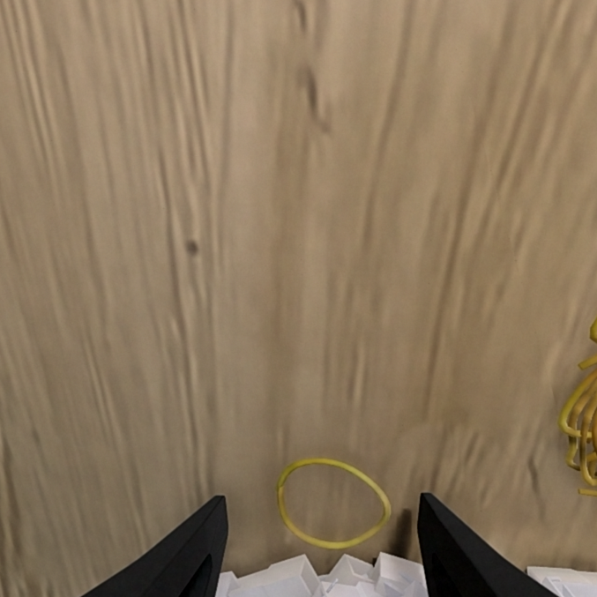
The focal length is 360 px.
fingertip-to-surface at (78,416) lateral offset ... 0.071 m to the left
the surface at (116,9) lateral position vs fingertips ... 0.042 m to the left
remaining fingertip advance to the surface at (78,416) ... 0.007 m
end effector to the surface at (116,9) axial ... 0.007 m
